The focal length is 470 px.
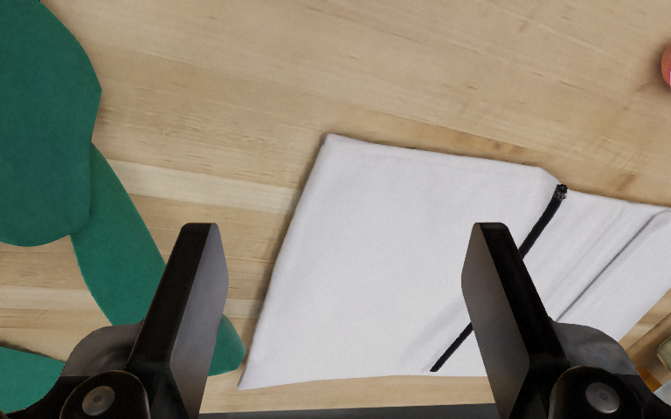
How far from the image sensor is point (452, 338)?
519 mm

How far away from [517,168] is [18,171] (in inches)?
13.63

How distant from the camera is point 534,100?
36.2 centimetres

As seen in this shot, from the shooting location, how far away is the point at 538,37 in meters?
0.327

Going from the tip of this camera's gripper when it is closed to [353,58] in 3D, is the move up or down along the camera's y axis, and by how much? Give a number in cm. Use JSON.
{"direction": "up", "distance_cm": 10.4}

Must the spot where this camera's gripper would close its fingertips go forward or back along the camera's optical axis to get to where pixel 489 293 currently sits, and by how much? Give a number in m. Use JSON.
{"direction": "back", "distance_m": 0.019}

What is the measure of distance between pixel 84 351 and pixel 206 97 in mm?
242

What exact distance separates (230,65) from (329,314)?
0.253m

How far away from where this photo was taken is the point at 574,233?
0.458 metres

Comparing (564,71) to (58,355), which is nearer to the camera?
(564,71)

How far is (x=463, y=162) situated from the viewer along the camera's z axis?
1.225ft

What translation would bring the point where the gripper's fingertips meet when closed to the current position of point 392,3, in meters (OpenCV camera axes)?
(0.033, -0.132, 0.174)

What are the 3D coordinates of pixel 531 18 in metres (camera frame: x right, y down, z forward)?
(0.132, -0.128, 0.317)

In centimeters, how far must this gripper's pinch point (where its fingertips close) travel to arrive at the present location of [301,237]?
26.8

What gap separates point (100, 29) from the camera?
261mm

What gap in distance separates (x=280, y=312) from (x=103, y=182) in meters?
0.204

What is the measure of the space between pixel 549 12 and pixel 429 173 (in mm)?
136

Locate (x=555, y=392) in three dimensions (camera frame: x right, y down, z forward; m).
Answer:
(0.033, 0.028, 0.071)

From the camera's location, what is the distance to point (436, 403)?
0.674 metres

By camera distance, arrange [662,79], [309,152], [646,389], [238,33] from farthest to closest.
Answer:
[662,79]
[309,152]
[238,33]
[646,389]

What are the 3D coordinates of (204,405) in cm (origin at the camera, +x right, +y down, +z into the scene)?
(-14.8, 22.3, 53.6)

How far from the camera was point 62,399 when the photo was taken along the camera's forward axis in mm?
74

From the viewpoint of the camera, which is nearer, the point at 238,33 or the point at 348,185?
the point at 238,33

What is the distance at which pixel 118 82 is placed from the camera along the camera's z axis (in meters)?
0.281

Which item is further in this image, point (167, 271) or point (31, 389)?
point (31, 389)

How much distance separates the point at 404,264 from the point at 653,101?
0.248 metres

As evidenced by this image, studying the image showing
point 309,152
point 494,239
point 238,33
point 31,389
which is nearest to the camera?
point 494,239
